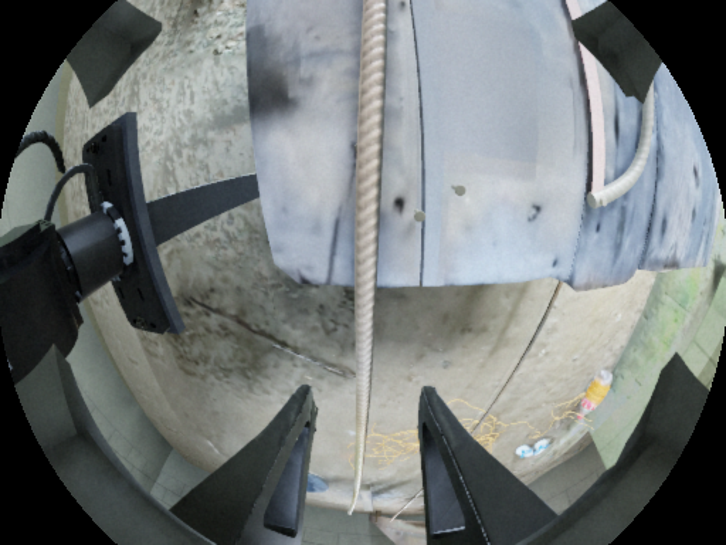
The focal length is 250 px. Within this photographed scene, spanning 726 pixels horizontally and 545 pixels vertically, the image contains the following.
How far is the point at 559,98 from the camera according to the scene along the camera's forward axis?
3.94 inches

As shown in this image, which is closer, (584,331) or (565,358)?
(584,331)

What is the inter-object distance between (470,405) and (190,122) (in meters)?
1.516

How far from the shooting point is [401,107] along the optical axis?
0.386ft

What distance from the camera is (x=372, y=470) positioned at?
131.7 cm

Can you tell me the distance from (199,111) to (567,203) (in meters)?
0.872

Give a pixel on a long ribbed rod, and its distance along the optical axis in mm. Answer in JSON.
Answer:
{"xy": [369, 205], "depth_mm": 128}

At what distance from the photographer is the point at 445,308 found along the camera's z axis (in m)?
0.762

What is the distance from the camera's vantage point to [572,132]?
10.9cm

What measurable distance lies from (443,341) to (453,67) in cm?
82.2

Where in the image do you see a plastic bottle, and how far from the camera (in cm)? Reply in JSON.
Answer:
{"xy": [594, 393], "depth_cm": 78.8}

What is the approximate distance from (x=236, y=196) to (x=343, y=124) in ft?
0.915

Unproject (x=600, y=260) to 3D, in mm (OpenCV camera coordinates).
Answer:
(198, -10, 144)

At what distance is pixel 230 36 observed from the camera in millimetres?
434

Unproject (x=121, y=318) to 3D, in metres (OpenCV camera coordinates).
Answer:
(-1.413, 0.269, 0.977)

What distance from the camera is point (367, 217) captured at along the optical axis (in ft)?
0.431

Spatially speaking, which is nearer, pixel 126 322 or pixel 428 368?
pixel 428 368

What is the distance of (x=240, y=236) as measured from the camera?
2.326 ft

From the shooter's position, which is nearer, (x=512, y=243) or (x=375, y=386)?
(x=512, y=243)
